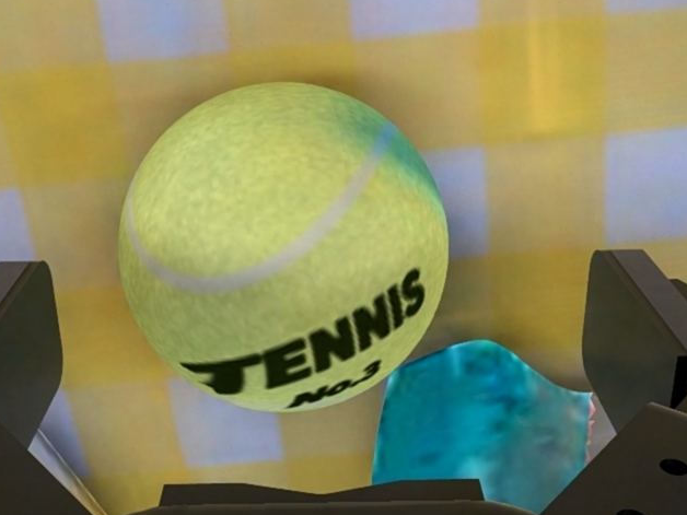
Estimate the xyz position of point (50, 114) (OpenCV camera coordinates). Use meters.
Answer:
(-0.067, -0.033, 0.210)

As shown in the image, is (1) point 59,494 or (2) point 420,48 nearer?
(1) point 59,494

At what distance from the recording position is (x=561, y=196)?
0.723 ft

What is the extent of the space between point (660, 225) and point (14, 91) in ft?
0.504

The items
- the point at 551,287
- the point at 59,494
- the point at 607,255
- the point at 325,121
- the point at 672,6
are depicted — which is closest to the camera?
the point at 59,494

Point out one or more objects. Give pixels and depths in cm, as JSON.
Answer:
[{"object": "yellow green tennis ball", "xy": [276, 307], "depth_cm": 15.7}]

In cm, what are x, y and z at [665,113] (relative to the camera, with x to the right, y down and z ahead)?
(7.3, -3.3, 21.4)

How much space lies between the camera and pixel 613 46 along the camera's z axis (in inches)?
8.18

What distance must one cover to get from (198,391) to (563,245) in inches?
3.89

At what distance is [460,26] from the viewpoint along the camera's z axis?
0.205 meters

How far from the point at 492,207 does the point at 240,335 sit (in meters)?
0.085

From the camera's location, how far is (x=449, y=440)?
21.6cm

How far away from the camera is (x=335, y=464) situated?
0.810 feet

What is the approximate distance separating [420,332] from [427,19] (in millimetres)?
72

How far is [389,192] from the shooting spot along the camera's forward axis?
0.164 metres

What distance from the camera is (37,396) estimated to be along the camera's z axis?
0.452 feet

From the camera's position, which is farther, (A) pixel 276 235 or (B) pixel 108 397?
(B) pixel 108 397

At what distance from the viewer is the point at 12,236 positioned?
0.221 m
